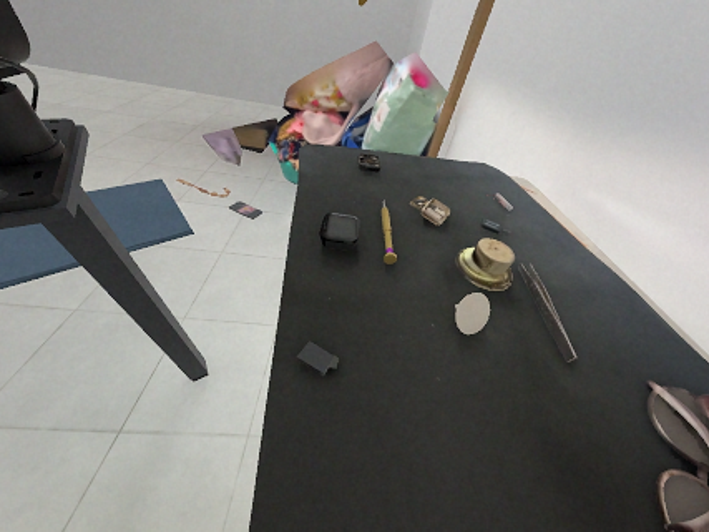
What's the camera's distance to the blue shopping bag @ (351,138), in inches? 47.2
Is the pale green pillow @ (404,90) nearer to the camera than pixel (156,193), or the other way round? pale green pillow @ (404,90)
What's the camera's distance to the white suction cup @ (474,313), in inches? 8.7
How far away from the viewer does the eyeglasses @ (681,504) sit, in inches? 6.0
